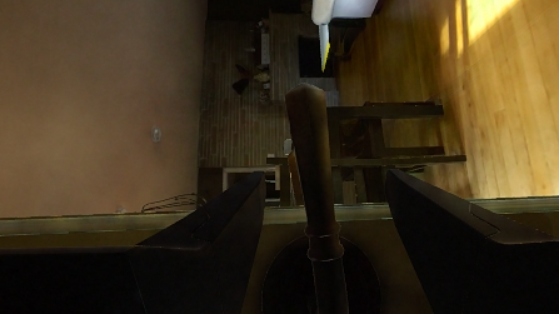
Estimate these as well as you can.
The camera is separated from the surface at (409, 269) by 16.0 centimeters.
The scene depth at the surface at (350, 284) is 15.2 centimeters.
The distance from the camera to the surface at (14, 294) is 4.0 centimeters.
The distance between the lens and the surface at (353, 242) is 16.4 centimeters.
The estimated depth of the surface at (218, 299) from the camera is 6.5 centimeters.
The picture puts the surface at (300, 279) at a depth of 15.4 centimeters.
